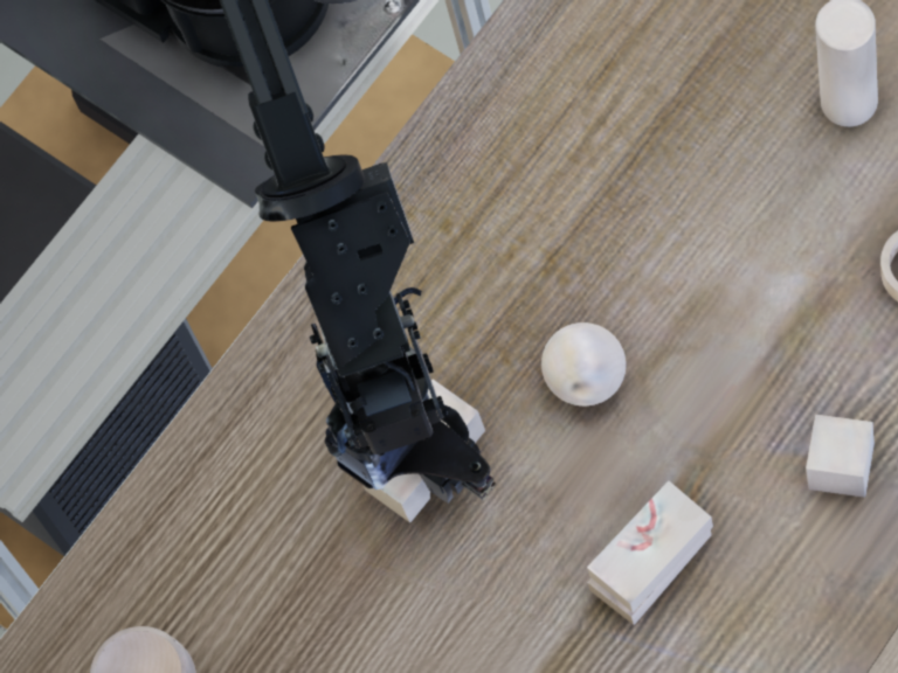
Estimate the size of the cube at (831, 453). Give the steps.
Physical size: about 3.2 cm
Endpoints: (809, 451), (870, 459)
Size in the image = sqrt((870 - 809)^2 + (459 - 451)^2) = 62 px
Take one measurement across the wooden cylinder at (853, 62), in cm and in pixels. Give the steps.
Physical size: about 3.0 cm
Endpoints: (818, 63), (876, 62)
Size in the image = sqrt((876 - 818)^2 + (63 - 62)^2) = 58 px
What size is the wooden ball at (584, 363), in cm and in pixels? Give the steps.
Physical size: about 4.2 cm
Endpoints: (541, 363), (625, 363)
Size in the image = 625 - 541 = 84 px
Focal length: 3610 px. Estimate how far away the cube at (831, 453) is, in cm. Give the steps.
Depth = focal length * physical size / size in the image = 3610 * 3.2 / 62 = 186.3 cm
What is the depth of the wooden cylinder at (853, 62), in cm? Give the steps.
Depth = focal length * physical size / size in the image = 3610 * 3.0 / 58 = 186.7 cm
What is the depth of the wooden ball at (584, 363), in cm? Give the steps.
Depth = focal length * physical size / size in the image = 3610 * 4.2 / 84 = 180.5 cm
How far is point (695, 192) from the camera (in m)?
1.87
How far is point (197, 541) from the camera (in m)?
1.82
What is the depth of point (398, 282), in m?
1.86
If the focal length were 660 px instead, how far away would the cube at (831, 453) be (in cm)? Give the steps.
Depth = focal length * physical size / size in the image = 660 * 3.2 / 62 = 34.1 cm
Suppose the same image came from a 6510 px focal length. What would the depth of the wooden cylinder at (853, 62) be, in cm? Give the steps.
Depth = focal length * physical size / size in the image = 6510 * 3.0 / 58 = 336.7 cm
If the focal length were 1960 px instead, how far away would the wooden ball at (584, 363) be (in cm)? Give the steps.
Depth = focal length * physical size / size in the image = 1960 * 4.2 / 84 = 98.0 cm
